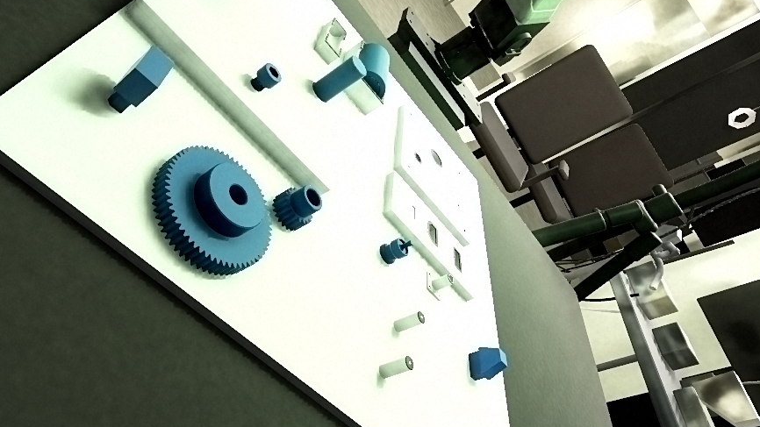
To fit around the large blue gear at (231, 215), the fingers should spread five centimetres.
The small blue gear at (302, 209) sits twenty-eight centimetres from the camera.
Comparing the large blue gear at (231, 215) and the light stand at (637, 212), the more distant object is the light stand.
